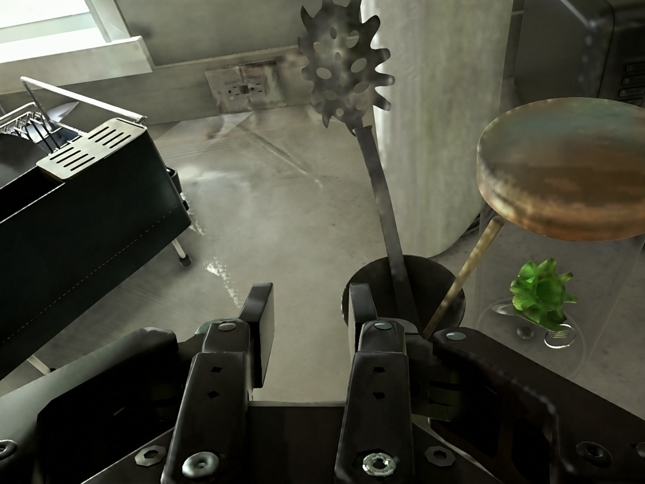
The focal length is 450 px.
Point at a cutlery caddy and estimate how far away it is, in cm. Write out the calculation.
Pixel: (123, 222)
Edges: (18, 177), (103, 296)
Size in the image = sqrt((103 - 18)^2 + (296 - 177)^2) = 146 px
Actual size: about 14.6 cm
Distance = focal length * actual size / size in the image = 450 * 14.6 / 146 = 45.0 cm
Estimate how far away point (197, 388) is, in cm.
8.6
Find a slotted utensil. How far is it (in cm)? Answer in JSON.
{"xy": [346, 19], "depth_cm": 28.4}
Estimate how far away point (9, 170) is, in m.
0.579
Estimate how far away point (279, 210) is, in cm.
63.8
